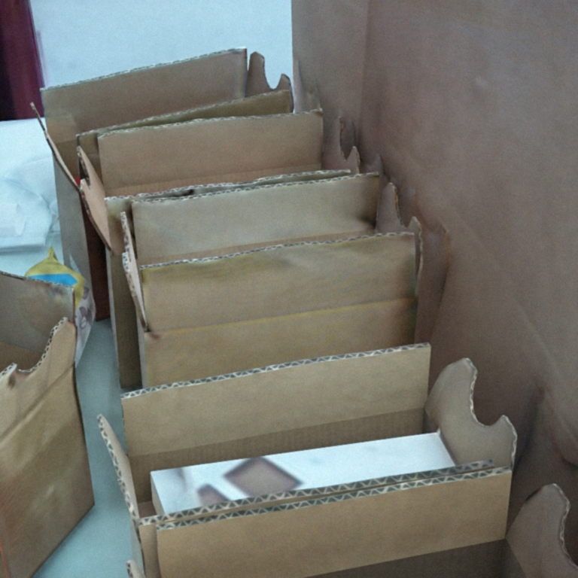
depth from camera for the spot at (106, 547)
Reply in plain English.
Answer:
The spot at (106, 547) appears at a camera distance of 87.5 cm.
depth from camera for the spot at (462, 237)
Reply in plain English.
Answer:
The spot at (462, 237) appears at a camera distance of 86.2 cm.
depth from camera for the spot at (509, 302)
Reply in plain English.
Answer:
The spot at (509, 302) appears at a camera distance of 79.8 cm.
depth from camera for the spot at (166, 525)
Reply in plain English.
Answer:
The spot at (166, 525) appears at a camera distance of 62.8 cm.
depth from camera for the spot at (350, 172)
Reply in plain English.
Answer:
The spot at (350, 172) appears at a camera distance of 94.6 cm.
